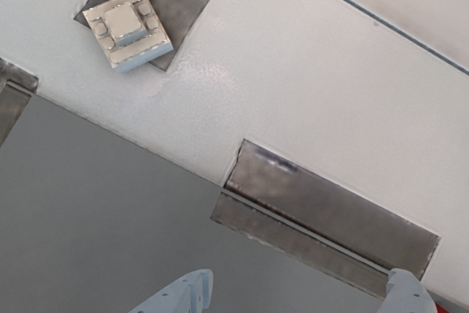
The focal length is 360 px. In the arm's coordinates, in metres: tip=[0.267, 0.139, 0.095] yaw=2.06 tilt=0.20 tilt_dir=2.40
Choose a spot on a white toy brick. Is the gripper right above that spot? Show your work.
White toy brick: at (122, 19)
Going straight down, the gripper lands at: (235, 221)
Error right in the image ≈ -0.057 m
Error up in the image ≈ 0.105 m
Image right, in the arm's axes = (cos(yaw), sin(yaw)) = (cos(2.06), sin(2.06)) = (-0.470, 0.883)
Image up, in the arm's axes = (-sin(yaw), cos(yaw)) = (-0.883, -0.470)
Move = error right × image right + error up × image up = -0.057 × (-0.470, 0.883) + 0.105 × (-0.883, -0.470) = (-0.066, -0.100) m
Goal = tip + move = (0.267, 0.139) + (-0.066, -0.100) = (0.201, 0.039) m
Distance to move = √((-0.066)² + (-0.100)²) = 0.120 m
Lined up (within 0.02 m)? 0.120 ≥ 0.02, so no
